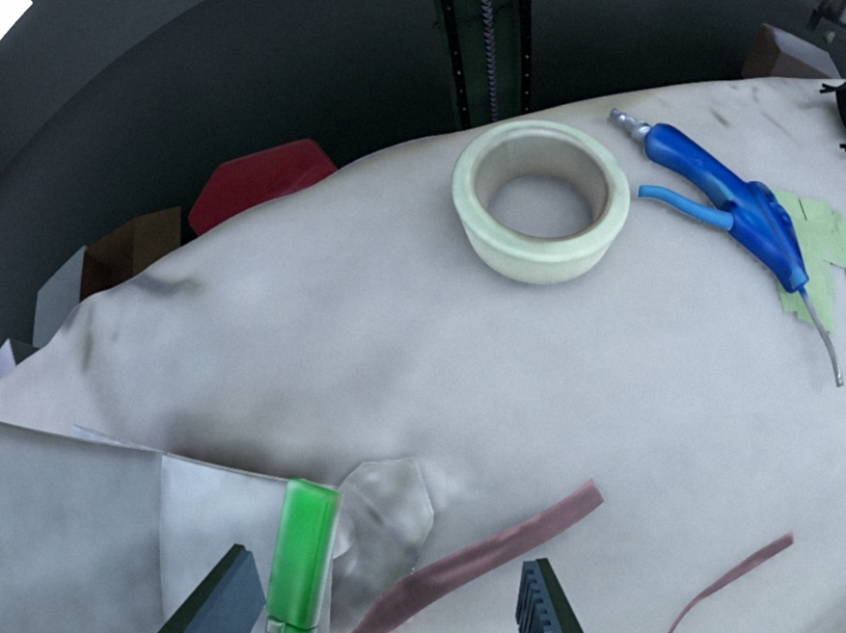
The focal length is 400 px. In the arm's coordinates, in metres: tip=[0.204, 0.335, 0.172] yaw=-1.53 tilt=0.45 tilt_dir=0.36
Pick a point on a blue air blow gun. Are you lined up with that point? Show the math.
Blue air blow gun: at (776, 239)
Where the gripper would land: (445, 525)
Gap right in the picture ≈ 0.255 m
Gap up in the picture ≈ 0.172 m
Picture right, in the arm's axes = (cos(yaw), sin(yaw)) = (cos(-1.53), sin(-1.53)) = (0.041, -0.999)
Picture up, in the arm's axes = (-sin(yaw), cos(yaw)) = (0.999, 0.041)
Move = gap right * picture right + gap up * picture up = 0.255 * (0.041, -0.999) + 0.172 * (0.999, 0.041) = (0.182, -0.248) m
New position = tip + move = (0.204, 0.335) + (0.182, -0.248) = (0.386, 0.087) m
Distance to move = sqrt(0.182^2 + (-0.248)^2) = 0.308 m
Lined up (within 0.02 m)? 0.308 >= 0.02, so no
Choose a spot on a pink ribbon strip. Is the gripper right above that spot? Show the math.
Pink ribbon strip: at (506, 547)
Where the gripper would land: (445, 525)
Gap right in the picture ≈ 0.037 m
Gap up in the picture ≈ -0.009 m
Picture right, in the arm's axes = (cos(yaw), sin(yaw)) = (cos(-1.53), sin(-1.53)) = (0.041, -0.999)
Picture up, in the arm's axes = (-sin(yaw), cos(yaw)) = (0.999, 0.041)
Move = gap right * picture right + gap up * picture up = 0.037 * (0.041, -0.999) + (-0.009) * (0.999, 0.041) = (-0.007, -0.037) m
New position = tip + move = (0.204, 0.335) + (-0.007, -0.037) = (0.197, 0.298) m
Distance to move = sqrt((-0.007)^2 + (-0.037)^2) = 0.038 m
Lined up (within 0.02 m)? 0.038 >= 0.02, so no
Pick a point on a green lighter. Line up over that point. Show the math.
Green lighter: at (286, 579)
Where the gripper would land: (445, 525)
Gap right in the picture ≈ -0.052 m
Gap up in the picture ≈ -0.014 m
Picture right, in the arm's axes = (cos(yaw), sin(yaw)) = (cos(-1.53), sin(-1.53)) = (0.041, -0.999)
Picture up, in the arm's axes = (-sin(yaw), cos(yaw)) = (0.999, 0.041)
Move = gap right * picture right + gap up * picture up = -0.052 * (0.041, -0.999) + (-0.014) * (0.999, 0.041) = (-0.016, 0.051) m
New position = tip + move = (0.204, 0.335) + (-0.016, 0.051) = (0.188, 0.386) m
Distance to move = sqrt((-0.016)^2 + 0.051^2) = 0.053 m
Lined up before moving (within 0.02 m)? 0.053 >= 0.02, so no
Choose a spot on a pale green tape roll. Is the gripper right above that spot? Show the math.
Pale green tape roll: at (507, 155)
Where the gripper would land: (445, 525)
Gap right in the picture ≈ 0.049 m
Gap up in the picture ≈ 0.231 m
Picture right, in the arm's axes = (cos(yaw), sin(yaw)) = (cos(-1.53), sin(-1.53)) = (0.041, -0.999)
Picture up, in the arm's axes = (-sin(yaw), cos(yaw)) = (0.999, 0.041)
Move = gap right * picture right + gap up * picture up = 0.049 * (0.041, -0.999) + 0.231 * (0.999, 0.041) = (0.233, -0.039) m
New position = tip + move = (0.204, 0.335) + (0.233, -0.039) = (0.437, 0.296) m
Distance to move = sqrt(0.233^2 + (-0.039)^2) = 0.236 m
Lined up (within 0.02 m)? 0.236 >= 0.02, so no
